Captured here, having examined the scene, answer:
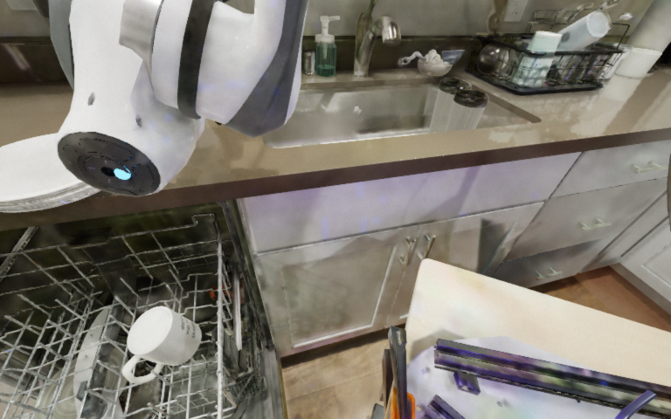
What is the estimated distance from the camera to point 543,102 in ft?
2.68

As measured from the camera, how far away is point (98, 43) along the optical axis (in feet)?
0.61

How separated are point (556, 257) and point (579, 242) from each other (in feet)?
0.32

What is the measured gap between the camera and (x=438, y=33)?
101.2 centimetres

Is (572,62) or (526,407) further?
(572,62)

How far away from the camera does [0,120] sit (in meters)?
0.58

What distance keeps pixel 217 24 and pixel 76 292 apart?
3.551ft

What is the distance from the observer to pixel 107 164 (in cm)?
21.3

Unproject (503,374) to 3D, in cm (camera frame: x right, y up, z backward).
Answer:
(18.7, -18.4, -30.3)

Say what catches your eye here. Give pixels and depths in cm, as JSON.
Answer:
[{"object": "cabinet door", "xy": [322, 313], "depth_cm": 88.1}, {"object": "black dish rack", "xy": [537, 70], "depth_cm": 80.3}, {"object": "white mug", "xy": [161, 327], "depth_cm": 48.3}, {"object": "drawer", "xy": [574, 217], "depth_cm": 92.5}]

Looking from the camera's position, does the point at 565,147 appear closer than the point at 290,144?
Yes

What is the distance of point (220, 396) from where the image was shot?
13.84 inches

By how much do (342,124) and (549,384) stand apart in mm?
879

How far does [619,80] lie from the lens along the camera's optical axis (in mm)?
1041

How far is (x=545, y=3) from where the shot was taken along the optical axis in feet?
3.45

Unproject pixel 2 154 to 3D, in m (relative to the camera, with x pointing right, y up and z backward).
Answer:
(-0.518, 0.085, -0.423)

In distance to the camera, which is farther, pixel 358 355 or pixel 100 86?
pixel 358 355

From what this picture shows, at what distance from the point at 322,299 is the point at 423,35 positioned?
99.9cm
